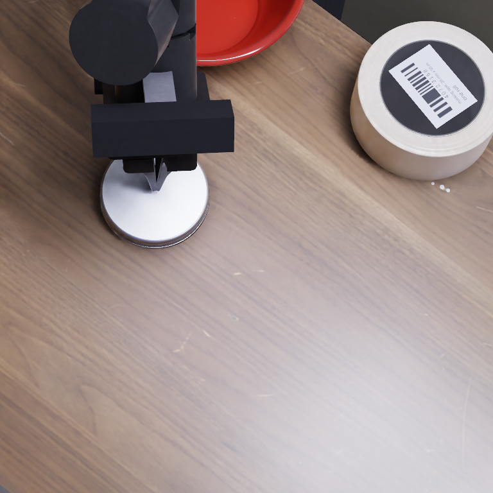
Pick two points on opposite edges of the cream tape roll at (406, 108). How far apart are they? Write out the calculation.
Physical size ≈ 12.5 cm
Edges: (421, 21), (421, 180)
Size in pixels = 180 - 21 = 159 px
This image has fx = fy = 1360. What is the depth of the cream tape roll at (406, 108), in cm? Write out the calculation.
Depth = focal length · physical size / size in pixels = 1360 · 12.5 / 159 = 106.9 cm
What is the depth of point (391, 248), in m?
1.056
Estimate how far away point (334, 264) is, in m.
1.049
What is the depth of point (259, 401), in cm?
101.0
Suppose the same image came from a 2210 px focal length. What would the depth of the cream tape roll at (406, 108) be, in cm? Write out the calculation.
Depth = focal length · physical size / size in pixels = 2210 · 12.5 / 159 = 173.7 cm
